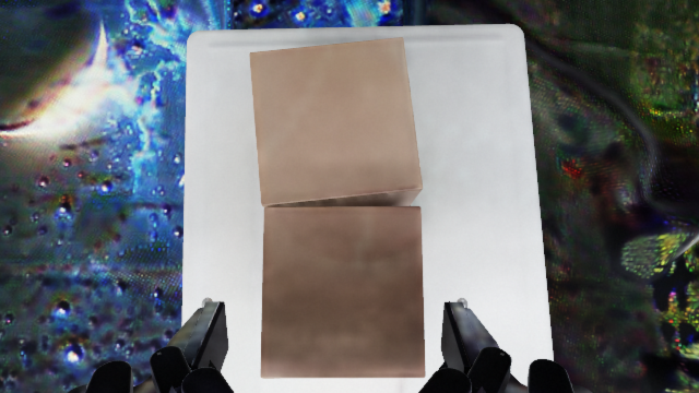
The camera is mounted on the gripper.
Hey, is the spot at [607, 75] within 36 inches of your fingertips right now? Format: JSON
Answer: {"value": true}
Does the spot at [599, 80] appear on the right-hand side relative to the gripper? Format: JSON
Answer: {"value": true}
Which gripper-frame move puts the fingers right at the spot at [421, 131], in inches? Format: JSON Count right and down and forward as positive.
Answer: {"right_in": 1.6, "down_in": -1.9, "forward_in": 2.9}
What's the end-effector-frame vertical offset between the gripper's line and the spot at [599, 80], in inches? Format: JSON Positive means down.
Answer: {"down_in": -1.7}
Work out how far the spot at [599, 80] is from the camera's viewpoint. Give it in inches. Format: JSON
Answer: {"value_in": 18.2}
